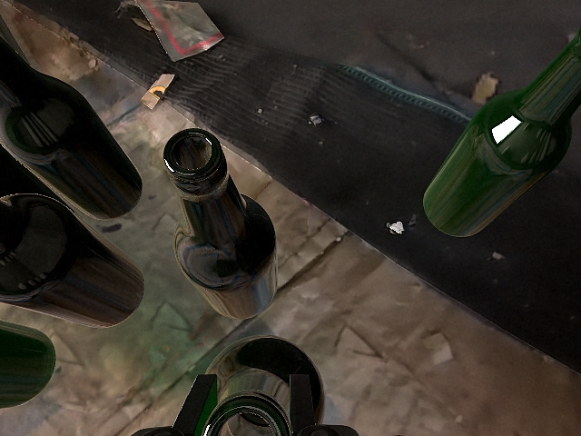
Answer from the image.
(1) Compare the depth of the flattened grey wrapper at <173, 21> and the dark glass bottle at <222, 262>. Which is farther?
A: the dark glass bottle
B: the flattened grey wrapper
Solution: B
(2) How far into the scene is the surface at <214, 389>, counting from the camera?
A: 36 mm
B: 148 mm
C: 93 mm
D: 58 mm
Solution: B
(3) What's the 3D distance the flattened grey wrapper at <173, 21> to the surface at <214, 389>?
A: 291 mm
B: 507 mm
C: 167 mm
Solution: B
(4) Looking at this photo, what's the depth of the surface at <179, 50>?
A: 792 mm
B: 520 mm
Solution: B
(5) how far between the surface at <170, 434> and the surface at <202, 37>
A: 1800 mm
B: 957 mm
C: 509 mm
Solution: C
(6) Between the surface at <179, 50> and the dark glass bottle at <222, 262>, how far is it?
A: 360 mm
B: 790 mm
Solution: A
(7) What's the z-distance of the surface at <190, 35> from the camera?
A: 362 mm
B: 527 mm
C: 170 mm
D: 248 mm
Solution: B
